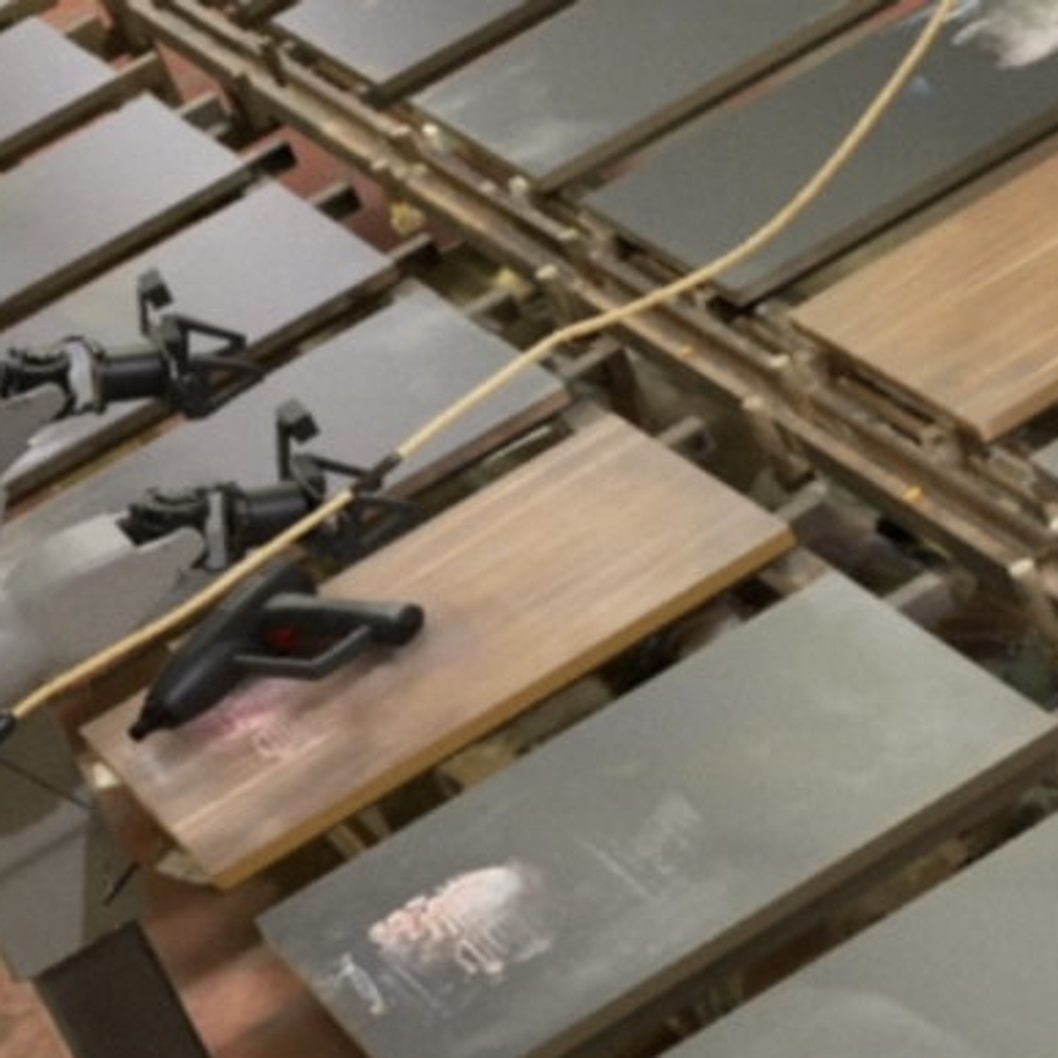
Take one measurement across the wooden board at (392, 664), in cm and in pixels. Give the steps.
True size ≈ 62.8 cm
Edge pixels: (148, 811), (708, 475)
Size in pixels = √((708 − 148)² + (811 − 475)²) = 653 px
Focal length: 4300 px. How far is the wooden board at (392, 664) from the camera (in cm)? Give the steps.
Distance from the camera = focal length × true size / size in pixels = 4300 × 62.8 / 653 = 413.5 cm
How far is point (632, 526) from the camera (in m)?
4.109
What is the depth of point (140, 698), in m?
4.213
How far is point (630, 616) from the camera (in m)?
3.961
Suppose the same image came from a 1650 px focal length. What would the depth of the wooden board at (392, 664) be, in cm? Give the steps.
Distance from the camera = focal length × true size / size in pixels = 1650 × 62.8 / 653 = 158.7 cm
